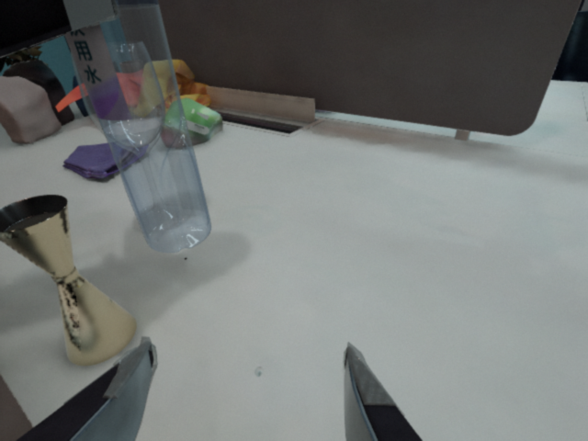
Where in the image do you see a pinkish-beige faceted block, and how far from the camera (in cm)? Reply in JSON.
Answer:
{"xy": [34, 116], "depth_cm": 68.9}

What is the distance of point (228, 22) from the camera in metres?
0.79

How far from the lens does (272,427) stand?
198 mm

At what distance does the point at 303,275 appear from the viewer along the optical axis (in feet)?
1.02

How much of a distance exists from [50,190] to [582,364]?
670 millimetres

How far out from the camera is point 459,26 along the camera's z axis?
522 millimetres

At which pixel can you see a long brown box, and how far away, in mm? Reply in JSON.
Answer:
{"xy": [294, 105], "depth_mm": 750}

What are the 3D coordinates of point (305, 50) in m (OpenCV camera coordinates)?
(0.026, -0.384, 0.702)

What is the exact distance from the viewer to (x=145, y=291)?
30.2 cm

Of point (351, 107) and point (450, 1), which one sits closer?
point (450, 1)

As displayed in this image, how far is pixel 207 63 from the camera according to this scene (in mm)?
896

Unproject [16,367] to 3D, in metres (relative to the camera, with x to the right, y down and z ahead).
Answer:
(-0.214, 0.114, 0.240)

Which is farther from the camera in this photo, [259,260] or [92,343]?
[259,260]

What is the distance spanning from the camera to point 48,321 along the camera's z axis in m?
0.28

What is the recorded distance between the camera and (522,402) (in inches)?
8.05

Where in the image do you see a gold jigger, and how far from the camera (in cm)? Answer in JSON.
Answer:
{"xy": [84, 314], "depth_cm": 22.7}

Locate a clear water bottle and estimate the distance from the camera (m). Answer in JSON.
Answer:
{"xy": [130, 47], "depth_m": 0.194}

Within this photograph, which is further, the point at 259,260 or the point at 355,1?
the point at 355,1

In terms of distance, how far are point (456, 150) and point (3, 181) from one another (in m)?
0.79

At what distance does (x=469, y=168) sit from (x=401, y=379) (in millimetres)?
397

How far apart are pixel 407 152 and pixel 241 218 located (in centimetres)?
33.8
